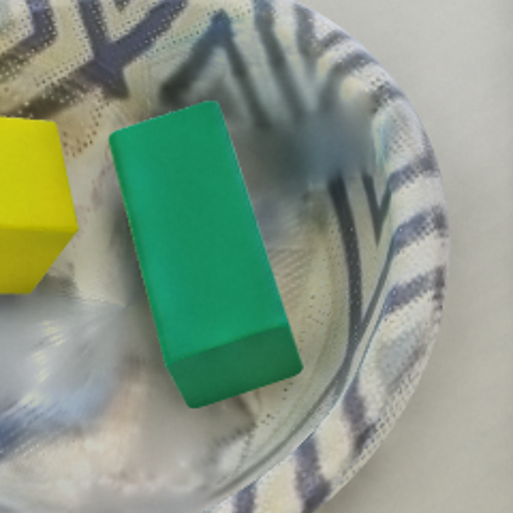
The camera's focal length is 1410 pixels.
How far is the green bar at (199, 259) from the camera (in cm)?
31.8
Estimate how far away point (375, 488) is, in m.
0.30
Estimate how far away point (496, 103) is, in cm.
34.6
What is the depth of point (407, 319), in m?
0.27
